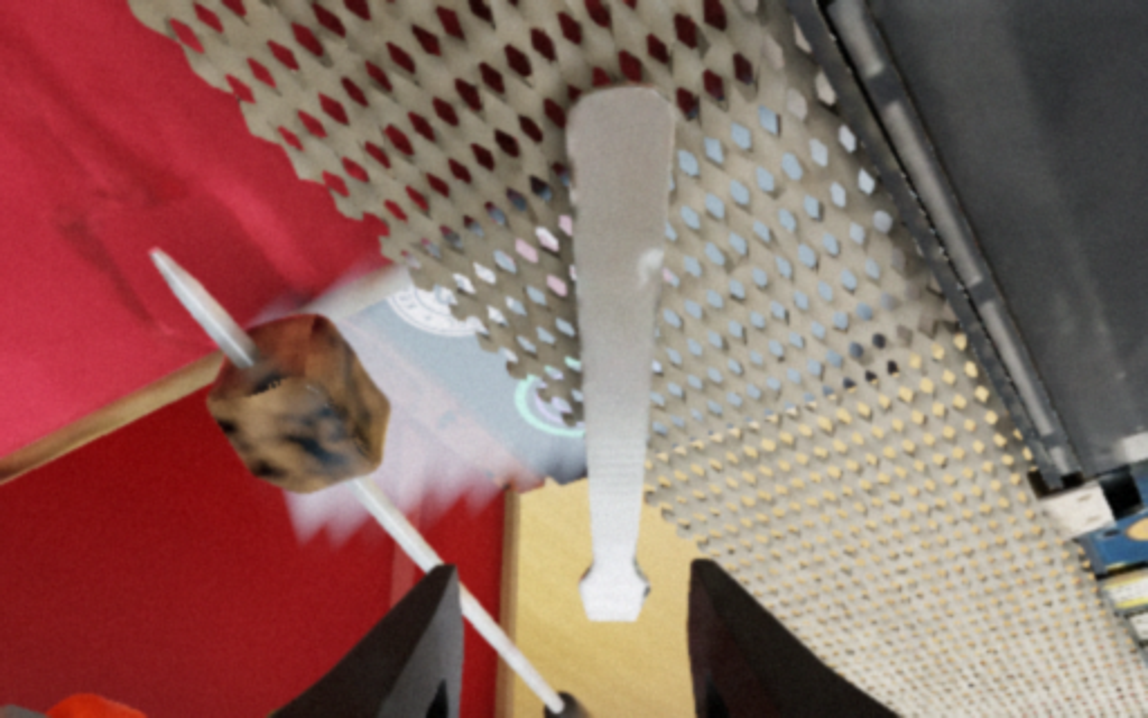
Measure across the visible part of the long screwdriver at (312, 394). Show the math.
Real size ≈ 1.9 cm
Endpoints: (235, 448), (360, 361)
Size in the image = √((360 − 235)² + (448 − 361)²) = 152 px
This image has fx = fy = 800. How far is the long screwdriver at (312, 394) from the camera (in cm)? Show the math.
Distance from the camera = focal length × real size / size in the image = 800 × 1.9 / 152 = 10.0 cm
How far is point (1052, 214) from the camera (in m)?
0.071
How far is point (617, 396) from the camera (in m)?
0.110
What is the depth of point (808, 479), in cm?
13.1
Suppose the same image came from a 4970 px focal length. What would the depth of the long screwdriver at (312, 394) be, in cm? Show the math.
Distance from the camera = focal length × real size / size in the image = 4970 × 1.9 / 152 = 62.1 cm
